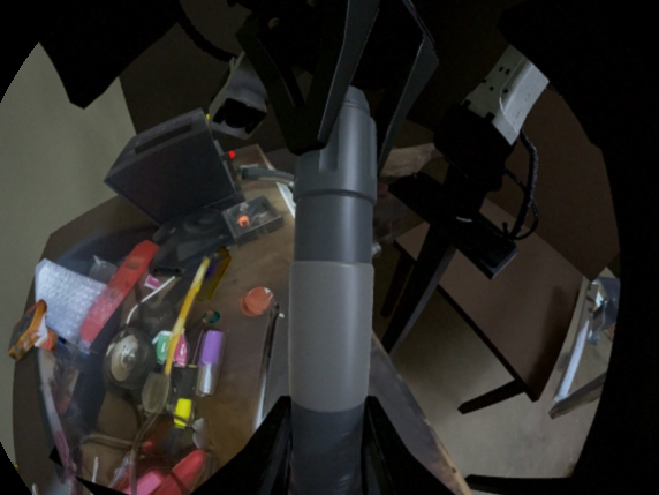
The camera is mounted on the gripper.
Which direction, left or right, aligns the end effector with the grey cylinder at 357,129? I'd say right.
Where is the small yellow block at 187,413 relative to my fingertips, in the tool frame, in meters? Move 0.13 m to the left, 0.11 m down and 0.05 m forward.
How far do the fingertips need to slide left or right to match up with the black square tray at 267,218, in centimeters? 9 cm to the left or so.
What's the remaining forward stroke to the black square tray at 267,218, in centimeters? Something like 28 cm.
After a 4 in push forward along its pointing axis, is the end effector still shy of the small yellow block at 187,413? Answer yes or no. No
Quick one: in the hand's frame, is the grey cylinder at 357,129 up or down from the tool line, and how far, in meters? Move 0.10 m up.
